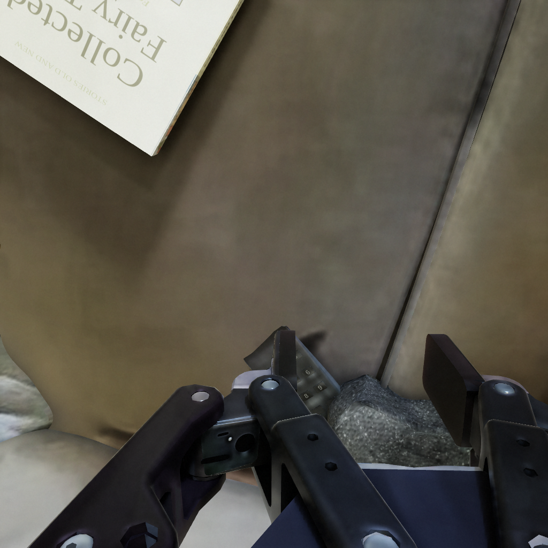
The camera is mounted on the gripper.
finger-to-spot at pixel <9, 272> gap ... 270 mm.
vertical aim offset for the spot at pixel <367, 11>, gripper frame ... Up 145 mm.
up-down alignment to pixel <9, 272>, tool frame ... Down 13 mm.
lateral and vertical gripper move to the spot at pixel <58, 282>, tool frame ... Left 191 mm; down 20 mm.
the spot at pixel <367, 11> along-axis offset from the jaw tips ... 120 mm.
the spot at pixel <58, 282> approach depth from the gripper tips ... 145 mm.
